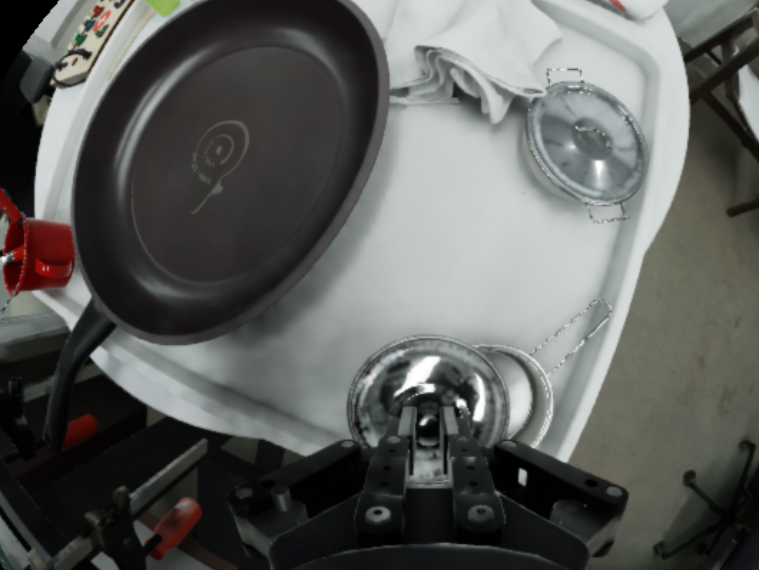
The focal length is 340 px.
What does the arm have to do, in the gripper's frame, to bring its fingertips to the red cup located at (49,269)? No need to be exact. Reply in plain English.
38 cm to the left, 11 cm up and 2 cm forward to reach the red cup located at (49,269).

What does the arm have to do, in the gripper's frame, to bring its fingertips to the frying pan located at (161,162)? No need to be exact. Reply in plain English.
25 cm to the left, 20 cm up and 7 cm forward to reach the frying pan located at (161,162).

Straight-line distance, gripper fingertips to the small steel pan located at (529,397)? No need to be exact. Use a full sentence.
The fingertips are 11 cm from the small steel pan located at (529,397).

